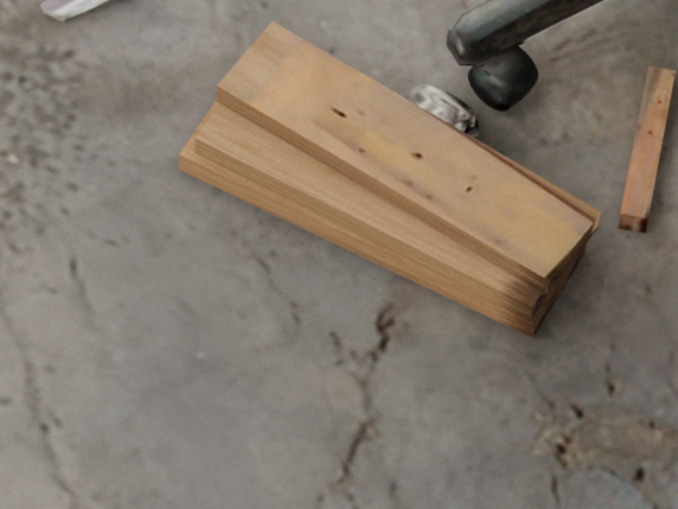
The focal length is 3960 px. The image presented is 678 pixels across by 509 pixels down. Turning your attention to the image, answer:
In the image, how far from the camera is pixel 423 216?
360.1cm

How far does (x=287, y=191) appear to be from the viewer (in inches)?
143.25

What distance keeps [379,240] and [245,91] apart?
0.19 metres

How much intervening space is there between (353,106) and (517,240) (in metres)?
0.21

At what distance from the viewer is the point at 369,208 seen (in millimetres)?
3617

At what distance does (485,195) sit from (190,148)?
28.6cm

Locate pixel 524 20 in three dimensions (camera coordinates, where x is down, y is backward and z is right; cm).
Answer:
(-21.7, -367.6, 17.2)

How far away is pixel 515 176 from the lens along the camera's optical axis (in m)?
3.61

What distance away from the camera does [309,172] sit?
363.6cm

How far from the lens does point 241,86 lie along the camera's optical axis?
3.65 meters

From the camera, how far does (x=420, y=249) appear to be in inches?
141.52

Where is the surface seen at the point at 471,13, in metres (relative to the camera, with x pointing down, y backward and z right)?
(-0.224, -3.684, 0.123)

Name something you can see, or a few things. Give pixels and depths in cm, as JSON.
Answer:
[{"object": "wooden planks", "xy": [530, 237], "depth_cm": 357.4}]

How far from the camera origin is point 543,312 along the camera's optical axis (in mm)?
3599

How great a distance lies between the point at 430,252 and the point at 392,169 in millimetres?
85
